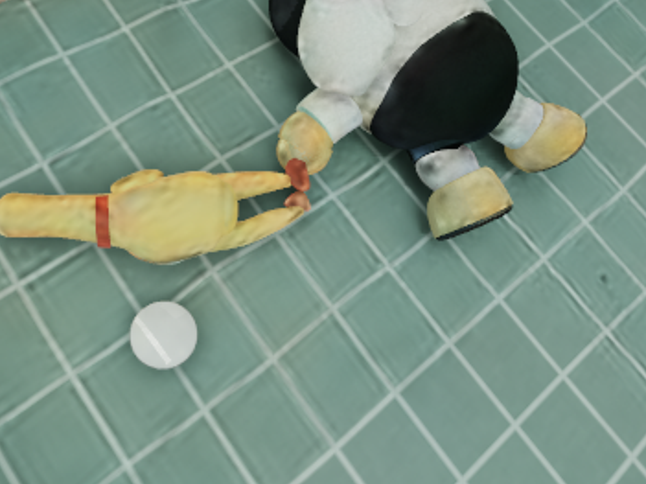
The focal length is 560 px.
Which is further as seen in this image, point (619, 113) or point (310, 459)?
point (619, 113)

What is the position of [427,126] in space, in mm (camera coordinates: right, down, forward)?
(48, -55, 274)

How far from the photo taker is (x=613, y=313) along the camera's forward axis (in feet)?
1.079

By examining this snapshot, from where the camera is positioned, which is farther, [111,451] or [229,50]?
[229,50]

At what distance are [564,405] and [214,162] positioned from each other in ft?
0.690

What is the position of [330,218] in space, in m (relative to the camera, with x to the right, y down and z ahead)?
(0.002, -0.013, 0.296)

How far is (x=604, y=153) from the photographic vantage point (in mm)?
367

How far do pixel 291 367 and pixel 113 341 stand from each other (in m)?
0.082

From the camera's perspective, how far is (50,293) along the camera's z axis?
0.241m

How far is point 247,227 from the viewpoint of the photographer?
0.261m

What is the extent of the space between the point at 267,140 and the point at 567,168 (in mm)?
181

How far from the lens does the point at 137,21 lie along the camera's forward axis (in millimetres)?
299

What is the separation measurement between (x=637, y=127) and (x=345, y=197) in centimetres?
20.7

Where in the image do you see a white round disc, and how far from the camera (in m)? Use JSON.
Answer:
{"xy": [159, 332], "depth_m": 0.240}

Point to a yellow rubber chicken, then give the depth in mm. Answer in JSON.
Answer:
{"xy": [184, 203], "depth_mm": 242}

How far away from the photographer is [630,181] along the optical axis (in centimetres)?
36.5

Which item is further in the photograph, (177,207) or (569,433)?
(569,433)

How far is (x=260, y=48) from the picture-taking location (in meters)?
0.317

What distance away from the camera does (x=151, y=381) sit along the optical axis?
0.243 metres
